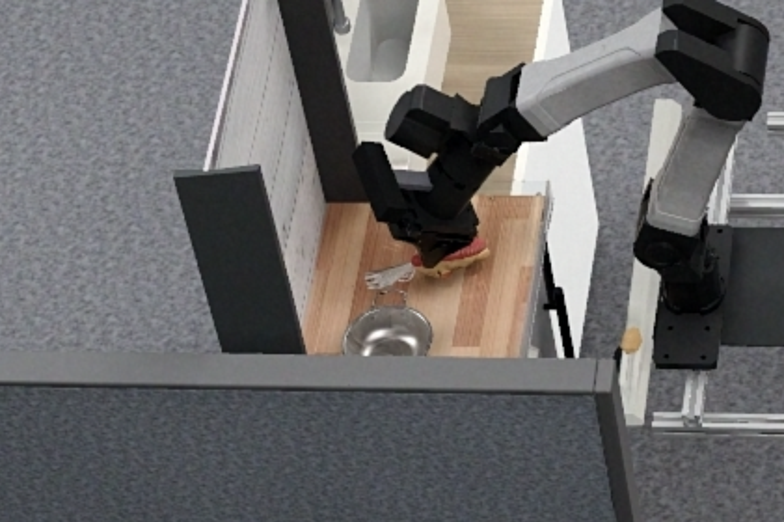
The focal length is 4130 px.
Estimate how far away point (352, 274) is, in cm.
459.6
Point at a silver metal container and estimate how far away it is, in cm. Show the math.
Pixel: (371, 338)
Edge pixels: (351, 322), (428, 322)
Size in pixels = 428 - 351 = 77 px
Real size ≈ 8.4 cm
Distance = focal length * real size / size in pixels = 4130 * 8.4 / 77 = 450.5 cm
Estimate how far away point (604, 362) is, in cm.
414.5
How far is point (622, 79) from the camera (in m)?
4.190
